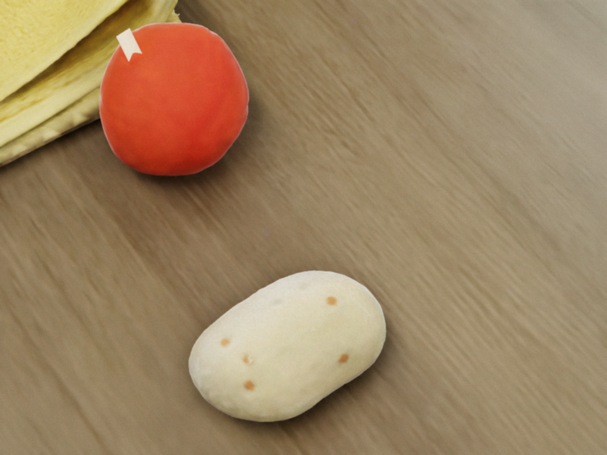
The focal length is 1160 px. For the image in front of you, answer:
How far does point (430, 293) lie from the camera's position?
0.380 meters

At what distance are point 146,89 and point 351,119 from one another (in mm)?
85

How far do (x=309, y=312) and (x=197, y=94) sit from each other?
8.3 cm

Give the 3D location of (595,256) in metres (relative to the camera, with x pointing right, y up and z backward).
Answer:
(0.098, -0.010, -0.388)

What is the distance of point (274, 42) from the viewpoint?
43.9 centimetres

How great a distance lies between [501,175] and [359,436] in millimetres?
110

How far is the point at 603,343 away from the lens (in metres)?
0.370

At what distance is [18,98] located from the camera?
40.8 centimetres

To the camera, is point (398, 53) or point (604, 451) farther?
point (398, 53)

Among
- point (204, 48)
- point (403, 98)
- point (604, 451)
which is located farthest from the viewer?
point (403, 98)

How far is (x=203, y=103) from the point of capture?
1.218 ft

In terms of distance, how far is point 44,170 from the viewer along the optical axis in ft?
1.334

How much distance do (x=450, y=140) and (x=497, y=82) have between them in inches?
1.29

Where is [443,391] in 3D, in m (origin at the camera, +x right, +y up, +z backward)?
(0.044, -0.051, -0.362)

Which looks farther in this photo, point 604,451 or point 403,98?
point 403,98

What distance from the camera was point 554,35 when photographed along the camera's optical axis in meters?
0.440

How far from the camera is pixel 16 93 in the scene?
1.341ft
